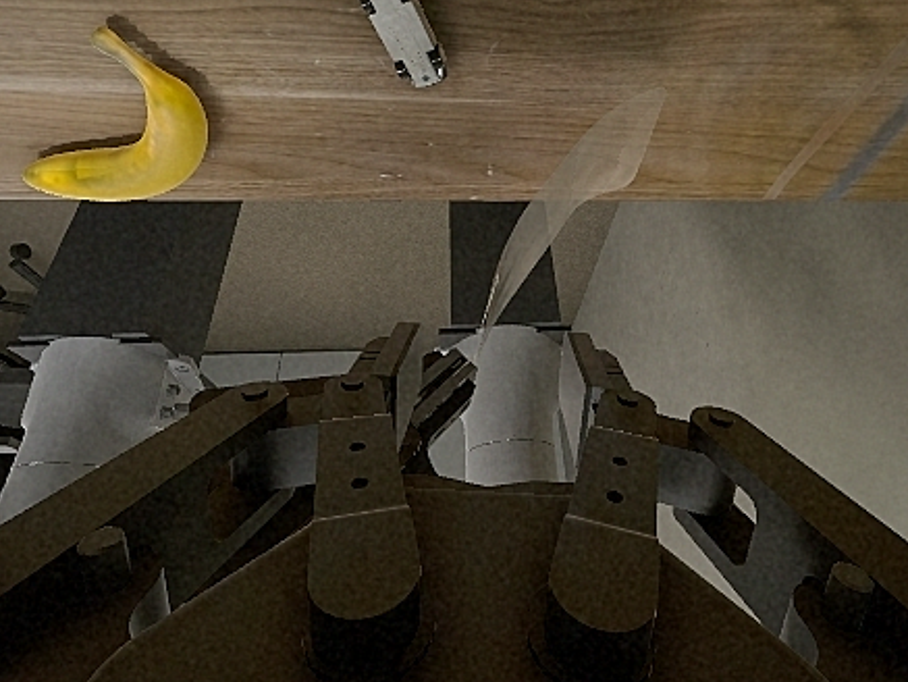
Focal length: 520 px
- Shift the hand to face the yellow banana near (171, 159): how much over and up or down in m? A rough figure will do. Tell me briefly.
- The move is 0.22 metres left and 0.05 metres up.
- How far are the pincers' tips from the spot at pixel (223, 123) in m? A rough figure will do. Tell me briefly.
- That's about 0.32 metres.
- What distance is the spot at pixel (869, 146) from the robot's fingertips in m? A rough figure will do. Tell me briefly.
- 0.43 metres, roughly.
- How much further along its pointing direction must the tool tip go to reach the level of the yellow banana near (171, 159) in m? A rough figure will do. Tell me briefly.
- Looks like 0.22 metres.
